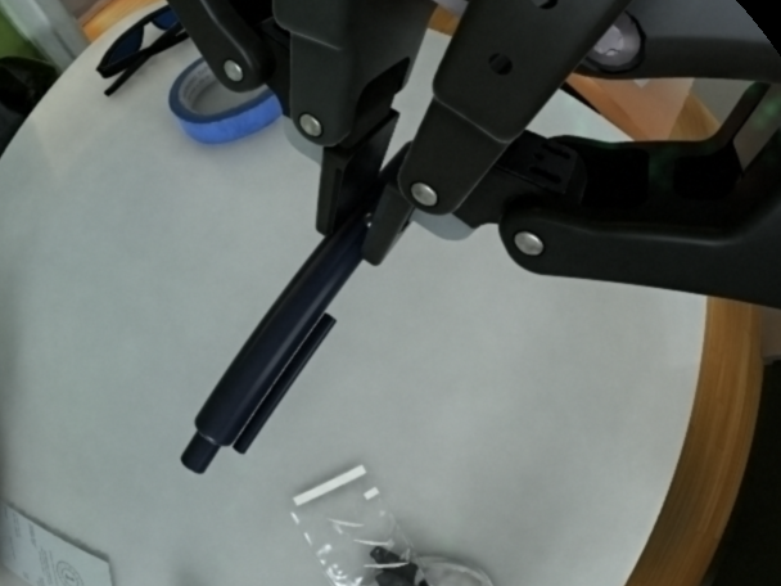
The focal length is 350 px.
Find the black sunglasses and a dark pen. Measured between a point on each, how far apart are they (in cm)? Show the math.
Black sunglasses: at (125, 50), depth ≈ 20.0 cm
Dark pen: at (329, 273), depth ≈ 8.8 cm
Offset across the image ≈ 35.6 cm
Depth offset = 20.0 - 8.8 = 11.2 cm
Total distance = √(offset across the image² + depth offset²) = √(35.6² + 11.2²) = 37.3 cm
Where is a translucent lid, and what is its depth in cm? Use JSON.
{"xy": [472, 582], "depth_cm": 17.5}
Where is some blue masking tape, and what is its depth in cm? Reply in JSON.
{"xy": [220, 126], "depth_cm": 18.7}
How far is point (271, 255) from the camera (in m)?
0.20
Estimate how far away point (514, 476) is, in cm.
18.9
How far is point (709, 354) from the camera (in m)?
1.02
